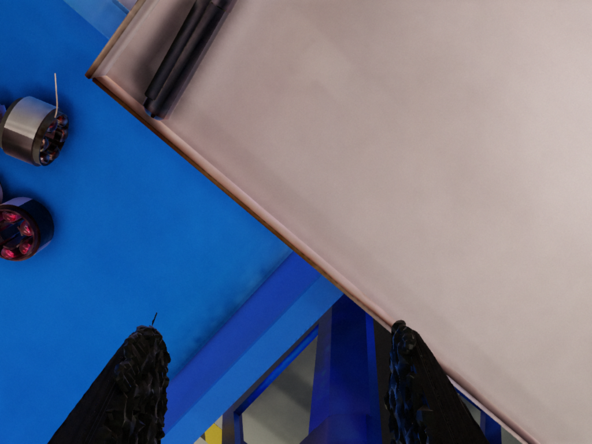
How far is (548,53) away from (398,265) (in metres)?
0.095

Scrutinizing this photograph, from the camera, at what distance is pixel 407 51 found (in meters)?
0.217

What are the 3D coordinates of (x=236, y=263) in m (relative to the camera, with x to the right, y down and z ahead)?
(-0.037, 0.026, 0.378)

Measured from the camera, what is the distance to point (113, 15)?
0.890 feet

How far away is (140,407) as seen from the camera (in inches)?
4.06

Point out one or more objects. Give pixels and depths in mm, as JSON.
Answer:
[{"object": "red wound stator", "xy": [28, 247], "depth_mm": 359}, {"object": "black pen", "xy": [160, 91], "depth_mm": 217}, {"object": "copper wound stator", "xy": [31, 120], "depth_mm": 328}]

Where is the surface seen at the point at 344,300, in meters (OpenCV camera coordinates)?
(0.080, 0.130, 1.000)

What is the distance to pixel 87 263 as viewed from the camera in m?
0.387

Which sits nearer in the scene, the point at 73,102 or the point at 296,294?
the point at 296,294

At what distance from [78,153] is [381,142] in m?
0.214

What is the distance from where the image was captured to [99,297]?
39.4 centimetres

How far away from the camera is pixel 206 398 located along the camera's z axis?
326mm

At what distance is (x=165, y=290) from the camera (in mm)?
388

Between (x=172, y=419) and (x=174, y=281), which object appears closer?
(x=172, y=419)

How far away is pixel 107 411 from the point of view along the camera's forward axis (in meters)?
0.090

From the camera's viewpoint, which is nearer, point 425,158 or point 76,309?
point 425,158

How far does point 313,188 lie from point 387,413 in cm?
27.6

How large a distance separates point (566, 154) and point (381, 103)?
7.0 centimetres
